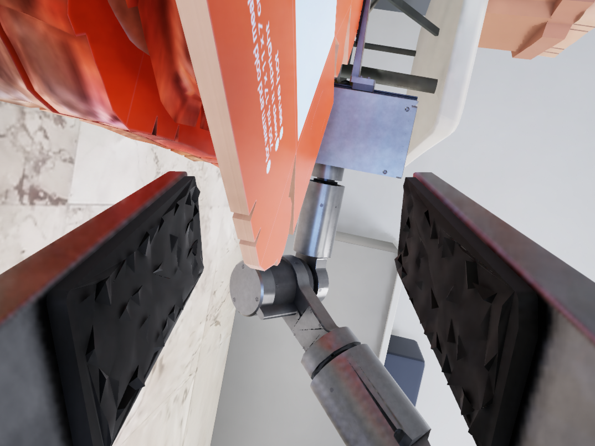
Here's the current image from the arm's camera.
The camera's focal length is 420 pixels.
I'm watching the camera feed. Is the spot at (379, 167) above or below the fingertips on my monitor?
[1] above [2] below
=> 1
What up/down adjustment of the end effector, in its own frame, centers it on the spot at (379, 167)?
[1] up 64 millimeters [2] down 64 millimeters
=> 2
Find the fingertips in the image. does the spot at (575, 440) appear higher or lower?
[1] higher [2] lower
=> 2
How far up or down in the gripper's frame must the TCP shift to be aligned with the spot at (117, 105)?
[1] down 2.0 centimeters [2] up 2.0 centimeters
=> 2
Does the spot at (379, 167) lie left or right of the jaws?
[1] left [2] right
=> 2
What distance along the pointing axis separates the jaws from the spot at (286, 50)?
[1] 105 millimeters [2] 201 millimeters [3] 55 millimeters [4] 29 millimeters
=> 1
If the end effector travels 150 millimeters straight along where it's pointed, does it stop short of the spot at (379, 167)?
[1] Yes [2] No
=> 1
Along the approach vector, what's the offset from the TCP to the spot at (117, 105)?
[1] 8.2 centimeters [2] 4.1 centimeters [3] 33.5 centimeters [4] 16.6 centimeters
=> 1
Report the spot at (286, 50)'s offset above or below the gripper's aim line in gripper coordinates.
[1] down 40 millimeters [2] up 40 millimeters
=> 2
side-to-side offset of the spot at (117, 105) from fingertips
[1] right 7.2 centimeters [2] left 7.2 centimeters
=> 2
